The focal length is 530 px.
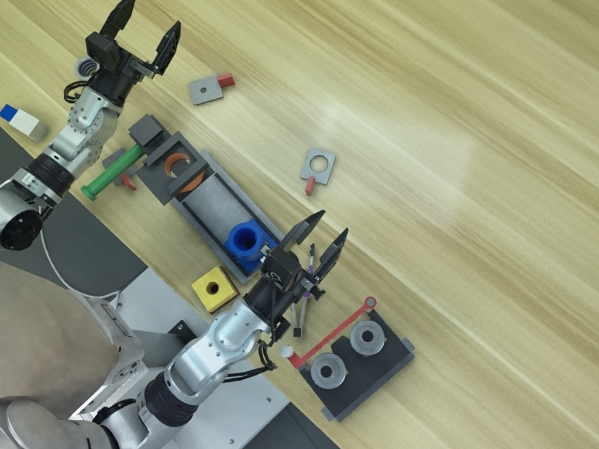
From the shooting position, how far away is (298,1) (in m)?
0.91

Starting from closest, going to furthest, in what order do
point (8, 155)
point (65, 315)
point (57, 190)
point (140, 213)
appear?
1. point (65, 315)
2. point (57, 190)
3. point (140, 213)
4. point (8, 155)

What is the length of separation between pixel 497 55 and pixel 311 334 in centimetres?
53.3

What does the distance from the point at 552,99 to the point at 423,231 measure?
294 millimetres

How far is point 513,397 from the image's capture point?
2.371ft

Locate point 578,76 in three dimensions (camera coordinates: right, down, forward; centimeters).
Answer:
(43.7, -23.3, 82.5)

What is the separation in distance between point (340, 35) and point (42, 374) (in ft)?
2.23

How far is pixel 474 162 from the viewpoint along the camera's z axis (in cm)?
80.9

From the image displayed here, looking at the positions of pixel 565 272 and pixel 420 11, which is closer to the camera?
pixel 565 272

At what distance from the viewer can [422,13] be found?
88.1 centimetres

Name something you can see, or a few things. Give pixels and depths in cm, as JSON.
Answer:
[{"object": "holder", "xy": [330, 366], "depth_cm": 62.3}, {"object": "small plate", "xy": [212, 85], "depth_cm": 88.4}, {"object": "dark grey rack", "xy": [355, 385], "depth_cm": 65.3}, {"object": "white block", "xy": [35, 128], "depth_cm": 87.5}]

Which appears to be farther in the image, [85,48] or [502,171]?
[85,48]

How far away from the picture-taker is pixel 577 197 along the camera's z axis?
30.69 inches

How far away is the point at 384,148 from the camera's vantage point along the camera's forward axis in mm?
830

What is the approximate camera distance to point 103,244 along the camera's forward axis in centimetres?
163.4

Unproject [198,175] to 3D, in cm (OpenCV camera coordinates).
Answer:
(-12.6, -6.2, 65.5)

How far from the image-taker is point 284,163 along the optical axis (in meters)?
0.84

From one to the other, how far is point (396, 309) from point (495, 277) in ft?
0.49
